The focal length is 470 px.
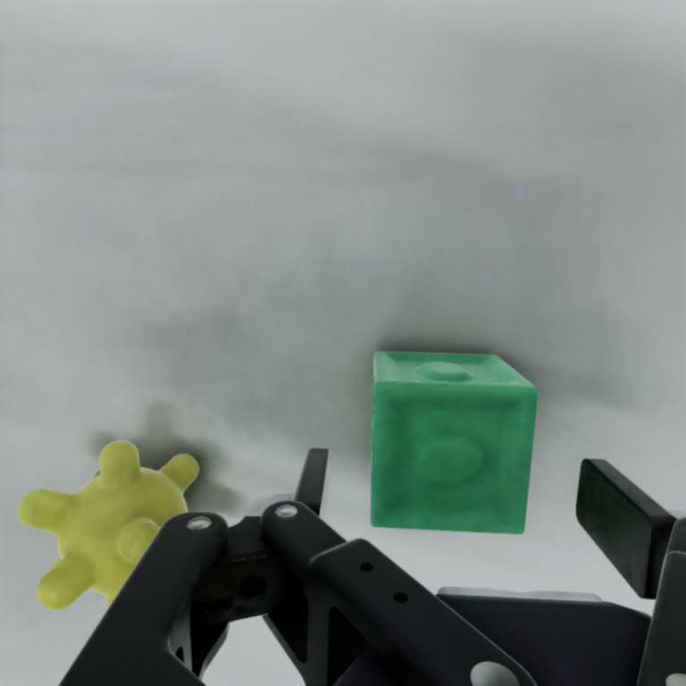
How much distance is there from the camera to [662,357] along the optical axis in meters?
0.205

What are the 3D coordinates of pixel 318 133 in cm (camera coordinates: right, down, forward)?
(-1.0, -8.7, 19.5)

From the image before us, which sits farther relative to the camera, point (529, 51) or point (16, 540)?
point (16, 540)

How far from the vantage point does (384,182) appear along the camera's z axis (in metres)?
0.197

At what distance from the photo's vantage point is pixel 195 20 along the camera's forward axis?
189mm

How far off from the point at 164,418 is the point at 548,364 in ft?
0.582

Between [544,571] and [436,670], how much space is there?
19.8 cm

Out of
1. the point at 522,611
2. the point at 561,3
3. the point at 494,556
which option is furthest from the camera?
the point at 494,556

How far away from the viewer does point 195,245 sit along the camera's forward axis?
206 millimetres

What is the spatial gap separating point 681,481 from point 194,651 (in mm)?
220

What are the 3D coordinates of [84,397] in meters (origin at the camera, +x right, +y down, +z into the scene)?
(-0.122, 0.026, 0.222)

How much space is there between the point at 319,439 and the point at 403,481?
63mm

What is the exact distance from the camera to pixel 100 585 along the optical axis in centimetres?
17.7

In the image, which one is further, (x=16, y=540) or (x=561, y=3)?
(x=16, y=540)

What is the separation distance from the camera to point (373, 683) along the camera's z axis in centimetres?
6.7

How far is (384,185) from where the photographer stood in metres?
0.198

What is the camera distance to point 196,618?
0.099m
